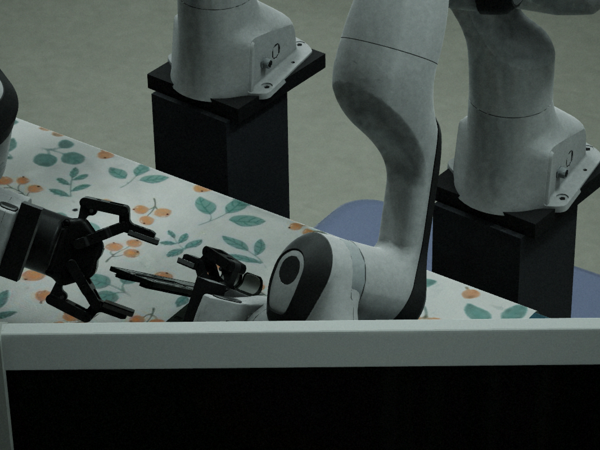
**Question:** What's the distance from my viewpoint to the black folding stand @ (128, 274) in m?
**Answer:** Approx. 2.72m

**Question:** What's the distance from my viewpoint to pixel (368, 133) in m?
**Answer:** Approx. 2.56m

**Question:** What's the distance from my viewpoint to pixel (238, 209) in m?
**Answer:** Approx. 3.11m

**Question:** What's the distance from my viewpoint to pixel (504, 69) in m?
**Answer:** Approx. 2.95m

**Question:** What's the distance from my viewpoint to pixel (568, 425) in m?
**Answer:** Approx. 1.59m

